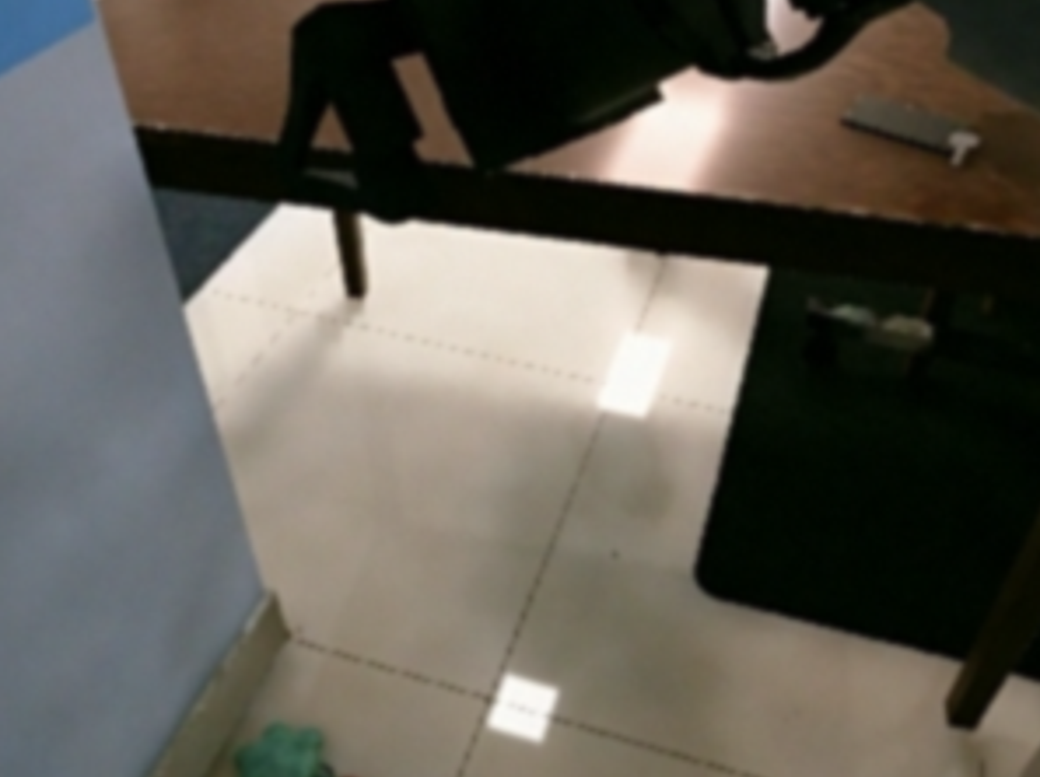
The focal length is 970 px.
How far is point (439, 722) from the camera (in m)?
1.202
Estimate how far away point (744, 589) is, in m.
1.367
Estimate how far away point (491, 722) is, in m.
1.205
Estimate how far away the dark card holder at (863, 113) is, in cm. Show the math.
Physical size ≈ 11.4 cm
Edges: (855, 105), (973, 149)
Apparent size = √((973 − 855)² + (149 − 105)²) = 126 px
Distance from the camera = focal length × physical size / apparent size = 970 × 11.4 / 126 = 87.8 cm
